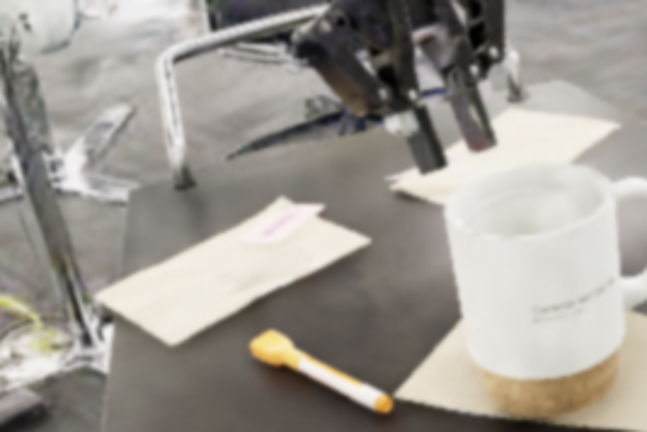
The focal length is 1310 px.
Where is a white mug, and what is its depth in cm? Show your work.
Location: (539, 290)
Edge pixels: (550, 162), (592, 404)
Size in pixels = sqrt((592 - 550)**2 + (404 - 162)**2) = 246 px
Physical size ~ 13.3 cm
Distance = focal length * physical size / size in pixels = 1310 * 13.3 / 246 = 70.8 cm
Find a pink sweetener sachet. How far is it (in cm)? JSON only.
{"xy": [277, 222], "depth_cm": 95.6}
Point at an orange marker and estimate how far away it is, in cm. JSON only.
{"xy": [362, 391], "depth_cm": 74.1}
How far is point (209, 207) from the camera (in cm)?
100.8
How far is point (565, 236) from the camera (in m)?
0.644
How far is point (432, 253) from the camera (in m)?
0.894
